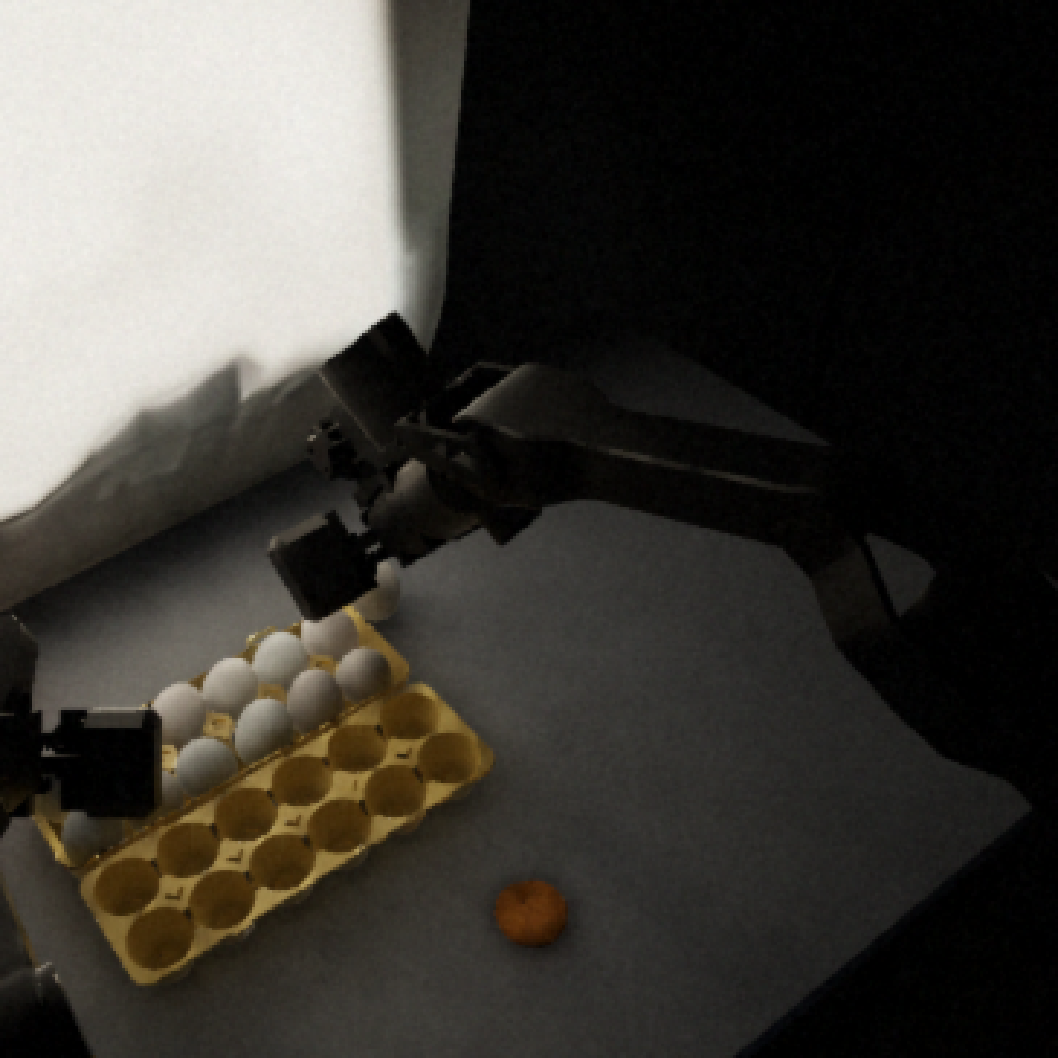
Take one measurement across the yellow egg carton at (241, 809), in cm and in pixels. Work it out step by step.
True size ≈ 26.7 cm
Edges: (89, 911), (427, 687)
Apparent size = √((427 − 89)² + (911 − 687)²) = 405 px
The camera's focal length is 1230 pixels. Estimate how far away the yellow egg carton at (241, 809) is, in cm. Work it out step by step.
Depth = focal length × true size / apparent size = 1230 × 26.7 / 405 = 81.1 cm
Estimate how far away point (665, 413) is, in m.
1.094
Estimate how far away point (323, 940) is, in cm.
76.2
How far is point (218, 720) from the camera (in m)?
0.847
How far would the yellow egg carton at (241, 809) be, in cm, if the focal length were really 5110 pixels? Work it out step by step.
Depth = focal length × true size / apparent size = 5110 × 26.7 / 405 = 336.9 cm
